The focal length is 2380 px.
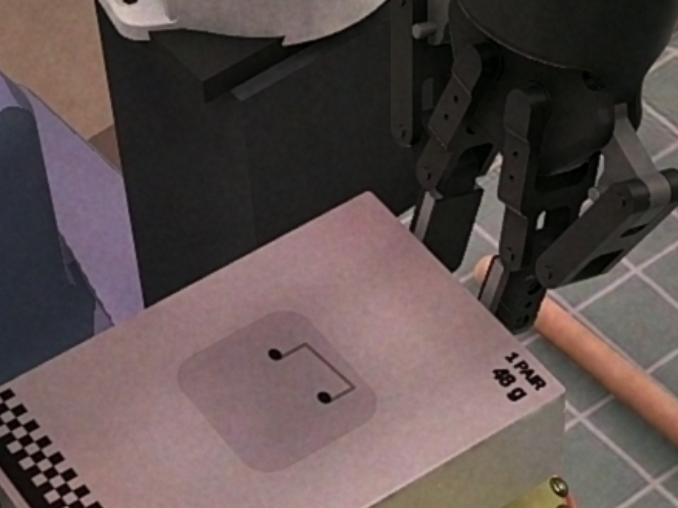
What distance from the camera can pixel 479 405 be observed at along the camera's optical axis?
797 mm

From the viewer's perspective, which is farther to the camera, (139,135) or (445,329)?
(139,135)

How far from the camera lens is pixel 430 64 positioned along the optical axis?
0.841 metres

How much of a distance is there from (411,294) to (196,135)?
0.441m

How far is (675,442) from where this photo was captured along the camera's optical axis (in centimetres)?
101.8

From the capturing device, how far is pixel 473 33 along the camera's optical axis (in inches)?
31.80

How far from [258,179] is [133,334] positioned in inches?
16.19

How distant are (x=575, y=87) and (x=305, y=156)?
0.477 meters

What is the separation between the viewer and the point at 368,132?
4.143ft

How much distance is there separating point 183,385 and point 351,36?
0.434 metres

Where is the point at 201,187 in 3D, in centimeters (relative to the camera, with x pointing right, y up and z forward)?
(-7.4, 3.6, 128.6)

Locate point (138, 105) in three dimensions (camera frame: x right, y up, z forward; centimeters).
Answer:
(-11.0, 8.1, 130.4)

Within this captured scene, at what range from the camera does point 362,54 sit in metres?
1.220

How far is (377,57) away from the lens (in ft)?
4.033

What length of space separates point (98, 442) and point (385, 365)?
101 millimetres

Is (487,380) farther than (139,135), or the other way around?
(139,135)

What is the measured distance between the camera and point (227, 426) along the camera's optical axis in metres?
0.794

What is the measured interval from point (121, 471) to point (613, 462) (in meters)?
0.304

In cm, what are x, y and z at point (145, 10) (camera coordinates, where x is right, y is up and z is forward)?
(-9.7, 12.3, 119.9)

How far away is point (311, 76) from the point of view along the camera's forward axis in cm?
120.4
